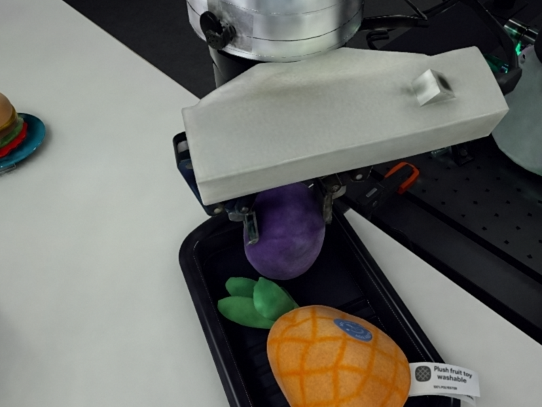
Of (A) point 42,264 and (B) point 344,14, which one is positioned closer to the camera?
(B) point 344,14

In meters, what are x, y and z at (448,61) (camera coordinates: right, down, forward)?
(0.077, -0.061, 0.200)

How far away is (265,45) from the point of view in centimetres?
21.0

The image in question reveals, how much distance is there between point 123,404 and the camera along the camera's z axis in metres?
0.366

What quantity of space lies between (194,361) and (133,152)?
0.859 feet

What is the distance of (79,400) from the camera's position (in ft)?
1.214

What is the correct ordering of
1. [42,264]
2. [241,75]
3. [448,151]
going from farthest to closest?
[448,151], [42,264], [241,75]

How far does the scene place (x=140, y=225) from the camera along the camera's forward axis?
0.477m

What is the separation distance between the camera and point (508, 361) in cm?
37.0

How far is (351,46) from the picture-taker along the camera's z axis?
2060 mm

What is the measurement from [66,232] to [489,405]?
0.403 m

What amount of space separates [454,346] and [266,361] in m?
0.152

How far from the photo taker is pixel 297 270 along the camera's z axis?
1.205 ft

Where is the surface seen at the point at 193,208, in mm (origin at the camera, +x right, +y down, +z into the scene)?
(-78, 5, 488)

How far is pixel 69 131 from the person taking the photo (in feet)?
1.885

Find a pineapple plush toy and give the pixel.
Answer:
(356, 395)

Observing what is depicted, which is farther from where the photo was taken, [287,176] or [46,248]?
[46,248]

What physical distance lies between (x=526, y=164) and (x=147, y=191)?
401 mm
